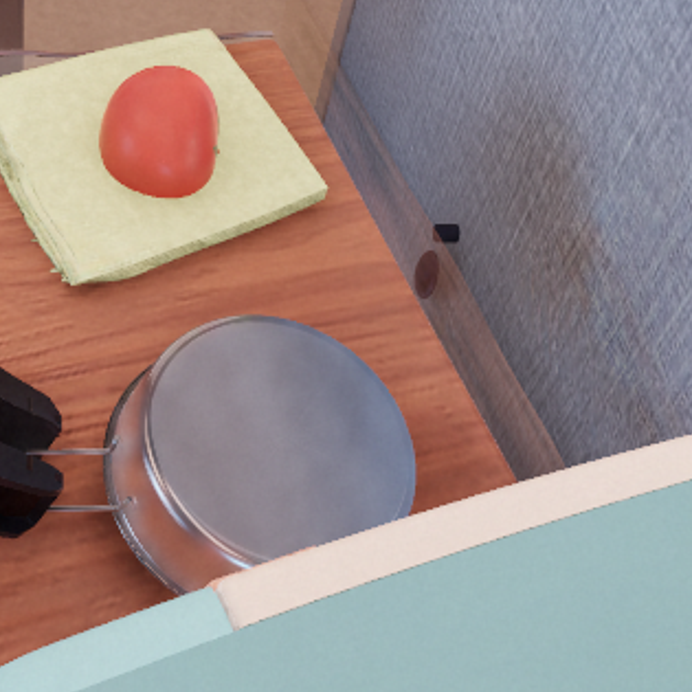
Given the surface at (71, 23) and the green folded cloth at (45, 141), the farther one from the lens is the surface at (71, 23).
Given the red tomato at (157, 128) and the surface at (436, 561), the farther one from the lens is the red tomato at (157, 128).
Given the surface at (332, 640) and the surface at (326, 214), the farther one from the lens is the surface at (326, 214).
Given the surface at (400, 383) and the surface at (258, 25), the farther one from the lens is the surface at (258, 25).
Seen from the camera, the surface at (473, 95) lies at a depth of 67.3cm.
